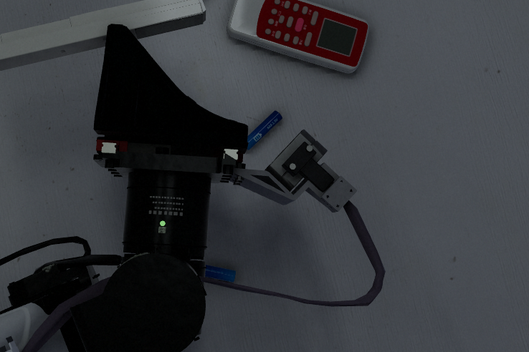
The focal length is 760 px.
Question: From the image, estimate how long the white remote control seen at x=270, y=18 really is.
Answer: 12.8 centimetres.

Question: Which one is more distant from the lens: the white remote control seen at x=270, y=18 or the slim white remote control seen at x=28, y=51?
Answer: The white remote control.

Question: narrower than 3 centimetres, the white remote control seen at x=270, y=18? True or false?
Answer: False.

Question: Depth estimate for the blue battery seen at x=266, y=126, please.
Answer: 68.4 centimetres.

